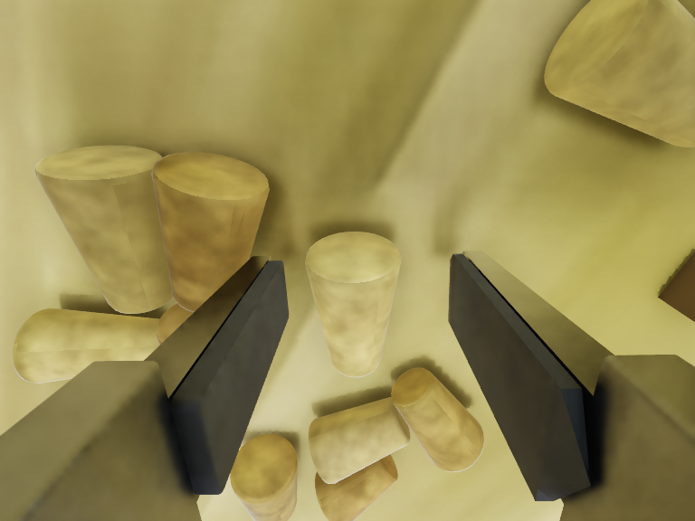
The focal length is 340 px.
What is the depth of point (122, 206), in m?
0.068
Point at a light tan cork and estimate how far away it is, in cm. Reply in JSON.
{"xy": [362, 319], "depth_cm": 7.9}
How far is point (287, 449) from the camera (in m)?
0.126
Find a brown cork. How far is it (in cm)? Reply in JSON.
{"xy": [419, 408], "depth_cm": 10.0}
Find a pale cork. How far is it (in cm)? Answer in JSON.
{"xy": [351, 445], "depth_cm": 10.8}
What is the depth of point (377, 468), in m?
0.122
